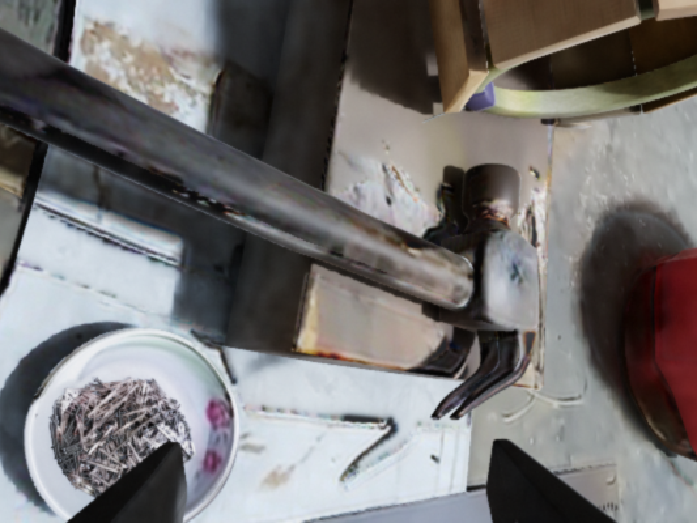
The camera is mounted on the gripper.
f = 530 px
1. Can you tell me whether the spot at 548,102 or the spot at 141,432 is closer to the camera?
The spot at 141,432
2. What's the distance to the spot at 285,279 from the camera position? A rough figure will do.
27 cm
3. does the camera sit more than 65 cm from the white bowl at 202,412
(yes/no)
No
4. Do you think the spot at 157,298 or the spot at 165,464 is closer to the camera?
The spot at 165,464
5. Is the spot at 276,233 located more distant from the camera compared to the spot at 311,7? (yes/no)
No
